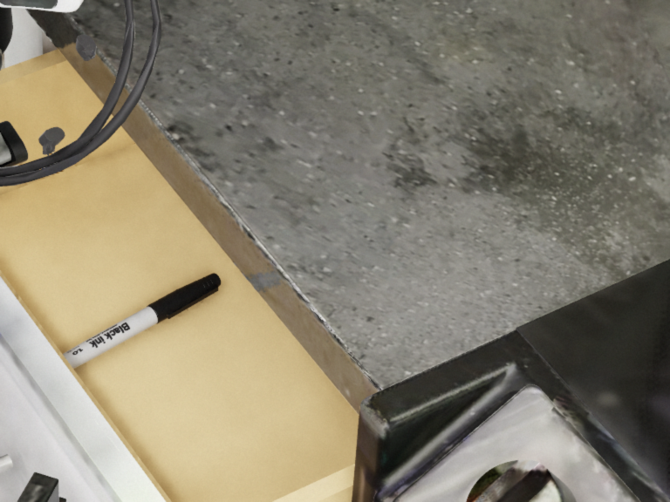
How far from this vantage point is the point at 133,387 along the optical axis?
4.950ft

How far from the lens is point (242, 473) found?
1.467 metres

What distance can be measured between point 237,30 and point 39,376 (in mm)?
259

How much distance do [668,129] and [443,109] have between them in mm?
128

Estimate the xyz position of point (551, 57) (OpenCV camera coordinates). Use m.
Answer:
(0.126, -0.113, 1.486)

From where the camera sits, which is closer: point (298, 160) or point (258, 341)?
point (298, 160)

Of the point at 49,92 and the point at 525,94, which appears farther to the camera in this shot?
the point at 49,92

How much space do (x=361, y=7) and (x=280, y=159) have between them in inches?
5.54

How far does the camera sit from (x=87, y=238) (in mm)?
1593

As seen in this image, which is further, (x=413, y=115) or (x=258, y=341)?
(x=258, y=341)

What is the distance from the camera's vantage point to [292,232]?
4.507 ft

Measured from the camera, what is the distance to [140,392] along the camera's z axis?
1506mm

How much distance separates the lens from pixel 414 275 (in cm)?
135.6

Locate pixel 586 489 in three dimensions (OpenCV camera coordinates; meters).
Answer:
(0.123, 0.117, 1.253)

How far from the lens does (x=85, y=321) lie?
5.065 ft

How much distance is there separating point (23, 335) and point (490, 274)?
253 millimetres

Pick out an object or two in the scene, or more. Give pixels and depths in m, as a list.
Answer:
- marker pen [108,339]: 1.520 m

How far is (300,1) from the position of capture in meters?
1.510
